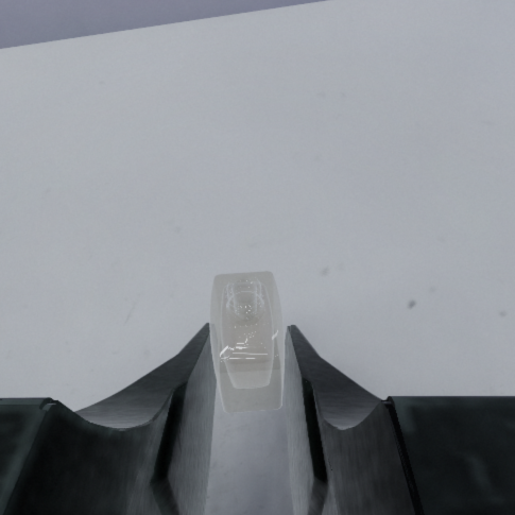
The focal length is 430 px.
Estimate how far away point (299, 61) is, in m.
0.382
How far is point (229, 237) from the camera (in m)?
0.247
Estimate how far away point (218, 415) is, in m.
0.182
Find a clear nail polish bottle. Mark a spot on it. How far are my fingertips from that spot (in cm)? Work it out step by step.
Where the fingertips would meet: pixel (249, 318), depth ≈ 14.3 cm
Clear nail polish bottle: pixel (249, 304), depth ≈ 11.2 cm
Ahead = object depth - fingertip depth = 11.2 - 14.3 = -3.1 cm
Right of the fingertips ≈ 0.0 cm
Down from the fingertips ≈ -0.8 cm
Distance = sqrt(ahead^2 + right^2 + down^2) = sqrt((-3.1)^2 + 0.0^2 + (-0.8)^2) = 3.2 cm
